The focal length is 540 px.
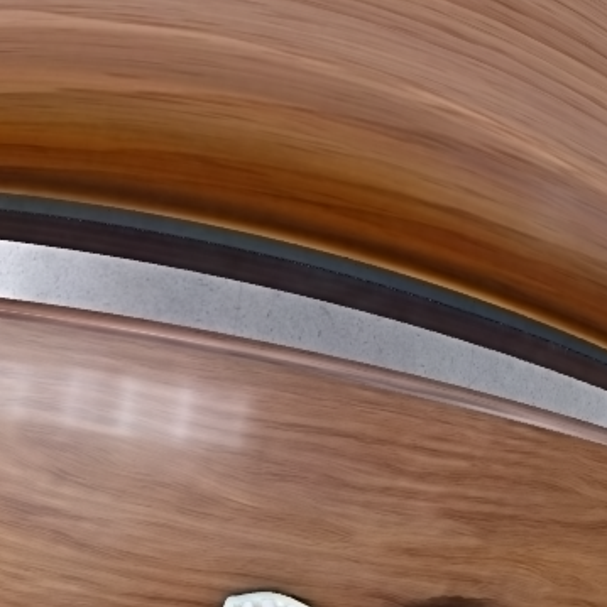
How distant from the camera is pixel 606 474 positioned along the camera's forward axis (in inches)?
8.60

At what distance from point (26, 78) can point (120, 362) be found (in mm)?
108

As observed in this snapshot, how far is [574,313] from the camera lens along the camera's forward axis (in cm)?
10.8

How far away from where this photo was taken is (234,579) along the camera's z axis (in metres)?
0.170

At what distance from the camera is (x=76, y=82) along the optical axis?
91 mm

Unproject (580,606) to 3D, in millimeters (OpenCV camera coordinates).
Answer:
(140, 128, 206)

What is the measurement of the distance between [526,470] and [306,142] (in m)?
0.171

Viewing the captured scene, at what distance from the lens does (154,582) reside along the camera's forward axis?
0.163 m

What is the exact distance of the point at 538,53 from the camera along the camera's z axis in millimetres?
120

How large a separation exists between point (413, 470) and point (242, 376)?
0.240 ft

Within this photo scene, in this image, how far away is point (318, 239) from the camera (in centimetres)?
9.6

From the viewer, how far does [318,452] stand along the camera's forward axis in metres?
0.185

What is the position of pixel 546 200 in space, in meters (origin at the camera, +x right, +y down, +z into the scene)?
(0.054, -0.025, 0.111)

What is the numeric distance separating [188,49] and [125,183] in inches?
1.24

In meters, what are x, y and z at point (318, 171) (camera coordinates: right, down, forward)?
(0.003, -0.024, 0.098)

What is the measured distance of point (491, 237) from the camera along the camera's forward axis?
105 millimetres
